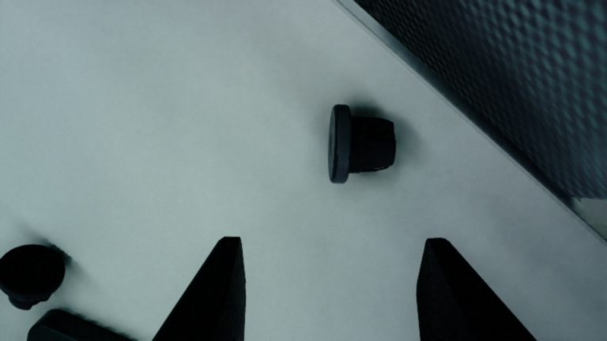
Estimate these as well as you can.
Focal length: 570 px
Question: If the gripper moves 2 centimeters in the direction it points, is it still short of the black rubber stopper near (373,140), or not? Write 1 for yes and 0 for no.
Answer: 1

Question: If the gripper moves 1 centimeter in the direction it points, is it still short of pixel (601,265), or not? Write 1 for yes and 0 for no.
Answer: 1

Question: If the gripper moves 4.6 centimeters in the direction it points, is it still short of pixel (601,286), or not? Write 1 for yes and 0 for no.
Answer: 0

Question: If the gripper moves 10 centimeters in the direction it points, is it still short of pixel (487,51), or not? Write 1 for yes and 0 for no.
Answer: 0

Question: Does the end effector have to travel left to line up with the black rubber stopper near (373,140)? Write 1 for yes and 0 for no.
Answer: 0

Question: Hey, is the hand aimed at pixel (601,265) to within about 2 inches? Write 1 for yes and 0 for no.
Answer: 0

